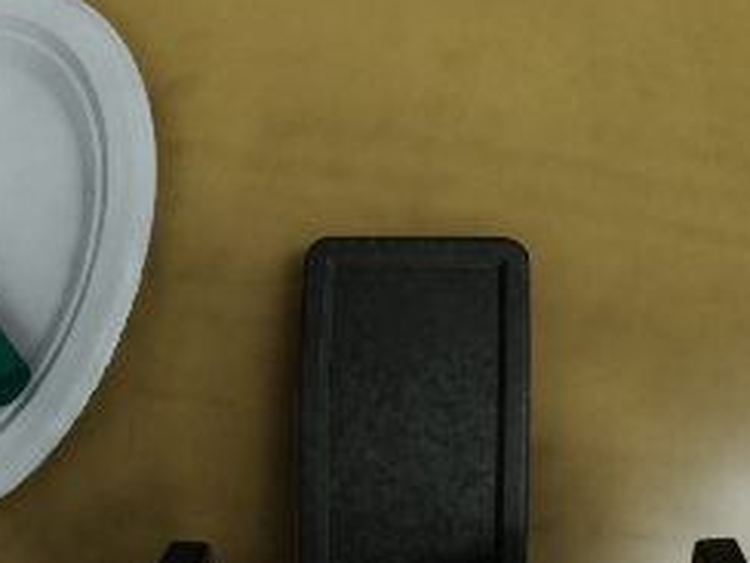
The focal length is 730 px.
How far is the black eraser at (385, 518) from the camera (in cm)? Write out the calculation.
Actual span ≈ 5.0 cm
Edge pixels: (295, 518), (527, 518)
Span in pixels = 527 − 295 = 232 px
Depth = focal length × actual span ÷ span in pixels = 730 × 5.0 ÷ 232 = 15.7 cm
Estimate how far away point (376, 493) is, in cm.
15.3
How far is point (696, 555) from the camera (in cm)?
11.4
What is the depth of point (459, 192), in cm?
18.7
